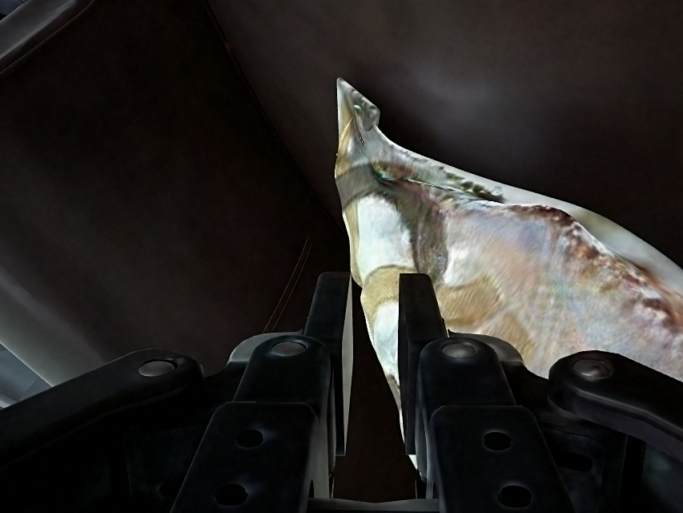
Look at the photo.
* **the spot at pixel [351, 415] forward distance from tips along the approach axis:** 34 cm
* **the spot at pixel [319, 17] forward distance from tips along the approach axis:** 30 cm
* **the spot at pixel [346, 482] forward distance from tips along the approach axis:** 31 cm
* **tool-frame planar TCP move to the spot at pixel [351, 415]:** left by 2 cm / down by 23 cm
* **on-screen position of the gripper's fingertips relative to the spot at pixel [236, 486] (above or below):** above
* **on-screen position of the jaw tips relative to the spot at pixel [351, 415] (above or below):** above
